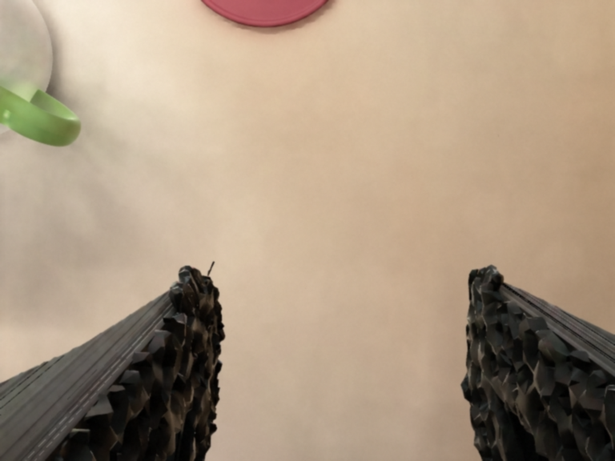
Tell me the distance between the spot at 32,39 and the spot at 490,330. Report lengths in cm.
Best guess: 27.5 cm.
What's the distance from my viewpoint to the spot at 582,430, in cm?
The depth is 6.4 cm.
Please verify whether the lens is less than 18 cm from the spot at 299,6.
nope
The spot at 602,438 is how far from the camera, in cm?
About 6.0 cm from the camera.
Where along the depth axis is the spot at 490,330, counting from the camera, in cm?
I'd estimate 9.1 cm.
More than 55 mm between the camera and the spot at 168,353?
yep
